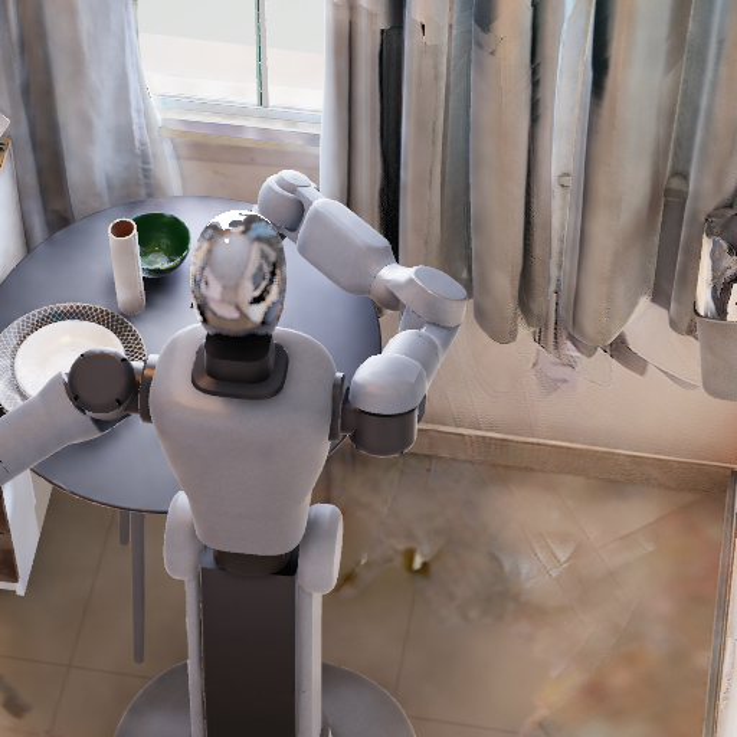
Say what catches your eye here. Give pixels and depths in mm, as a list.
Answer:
- grey cylinder (121,231): 4355 mm
- grey curtain (507,187): 4387 mm

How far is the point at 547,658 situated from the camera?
4.918 meters

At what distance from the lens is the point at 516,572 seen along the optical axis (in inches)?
198.62

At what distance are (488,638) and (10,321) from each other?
116.3cm

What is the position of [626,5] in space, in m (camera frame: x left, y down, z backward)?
(-0.412, -0.579, -4.044)

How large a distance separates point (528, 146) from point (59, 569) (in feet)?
4.560

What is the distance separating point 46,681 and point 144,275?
2.944 ft

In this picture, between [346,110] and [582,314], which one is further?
[582,314]

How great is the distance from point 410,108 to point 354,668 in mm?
1198

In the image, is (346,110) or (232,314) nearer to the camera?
(232,314)

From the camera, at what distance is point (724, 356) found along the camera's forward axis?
4378mm

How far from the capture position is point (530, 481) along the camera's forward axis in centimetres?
518.5

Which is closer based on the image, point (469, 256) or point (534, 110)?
point (534, 110)

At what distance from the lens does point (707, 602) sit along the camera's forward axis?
16.396 ft

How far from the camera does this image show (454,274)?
469.9cm

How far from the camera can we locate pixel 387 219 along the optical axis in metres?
4.533

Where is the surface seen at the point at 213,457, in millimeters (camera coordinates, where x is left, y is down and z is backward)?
(226, 130, -3713)

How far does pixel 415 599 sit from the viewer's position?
500.5 cm
